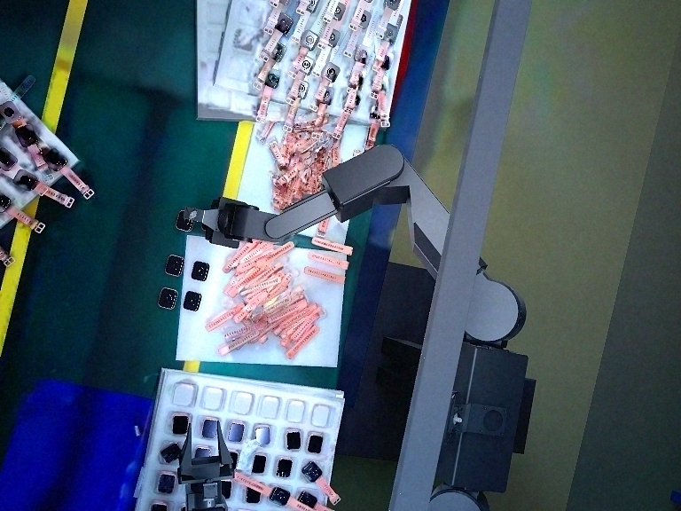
1. In this image, is the watches near column 24, row 129 over 1 metre away from the camera?
Yes.
2. Please tell me the depth of the watch near column 280, row 494 as seen from the camera. Tell me briefly.
About 1.59 metres from the camera.
3. How far is the spot at pixel column 159, row 229 from me, looking through this camera? Tell me briefly.
Roughly 1.58 metres.
4. How far is the crumpled white sheet near column 245, row 460 from where the picture was taken? Answer in a sentence.
It's 1.58 metres away.
